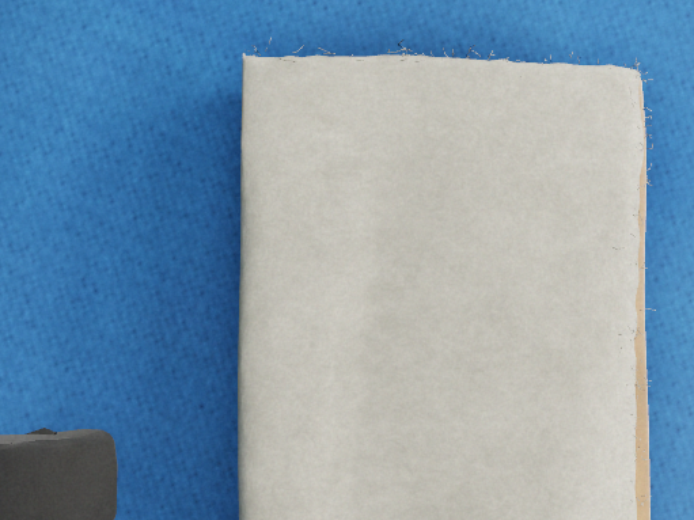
The vector from the surface at (19, 15) to the surface at (189, 57) has a length of three centimetres.
The z-distance from the camera to the surface at (189, 57) is eighteen centimetres.
The distance between the lens and the surface at (363, 82) is fourteen centimetres.
The distance between the lens and the surface at (437, 198) is fourteen centimetres.
The camera's distance to the surface at (173, 365) comes out to eighteen centimetres.
